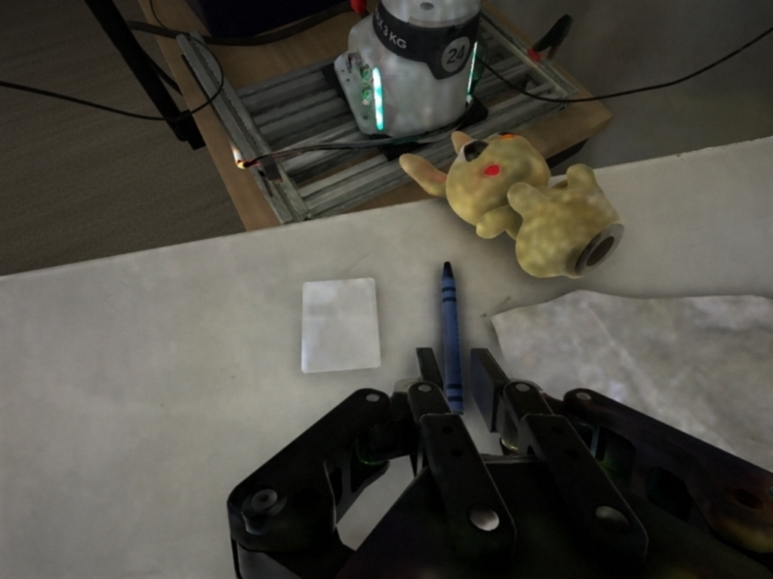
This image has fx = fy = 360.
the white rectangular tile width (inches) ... 1.6
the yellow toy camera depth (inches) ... 7.2
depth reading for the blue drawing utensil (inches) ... 6.6
